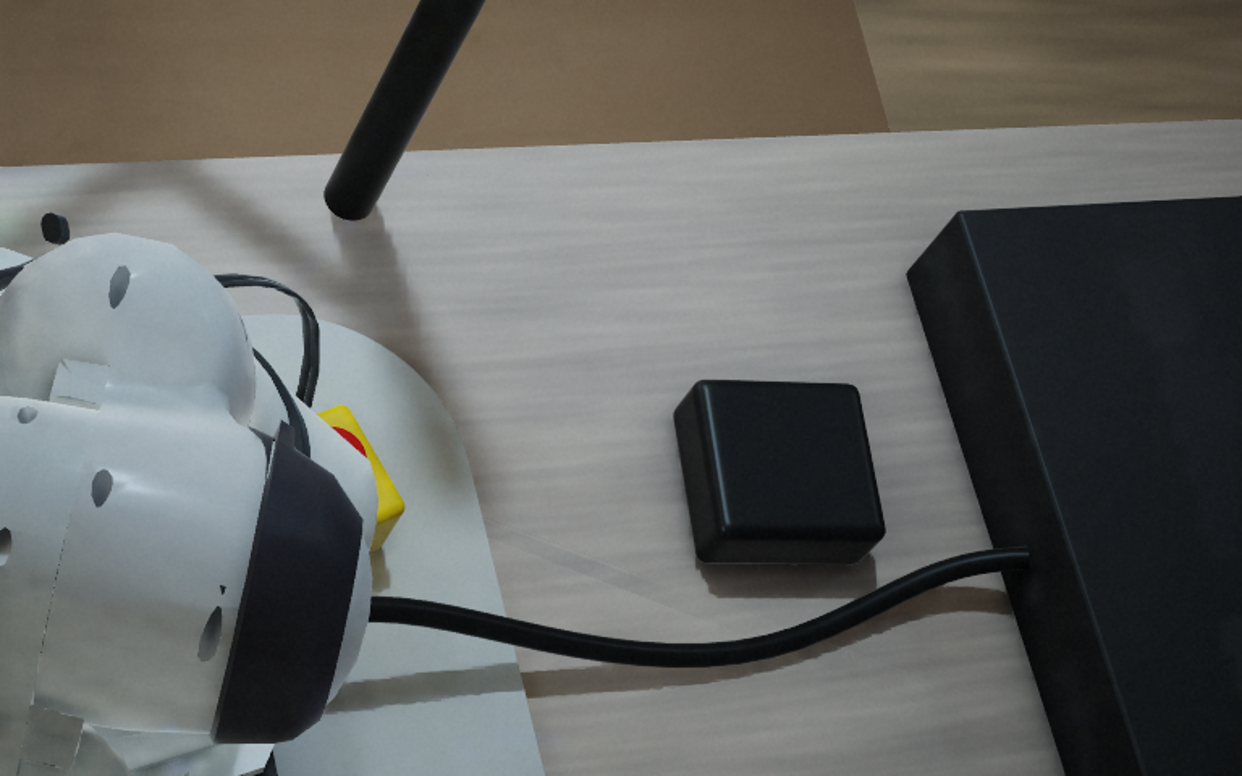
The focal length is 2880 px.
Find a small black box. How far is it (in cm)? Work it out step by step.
Location: (757, 464)
Edges: (682, 471), (874, 471)
Size in the image = 874 - 682 = 192 px
Real size ≈ 12.7 cm
Distance = focal length * real size / size in the image = 2880 * 12.7 / 192 = 190.5 cm
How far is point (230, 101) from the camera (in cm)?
292.4
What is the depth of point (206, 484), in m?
1.000
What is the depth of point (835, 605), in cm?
189.7
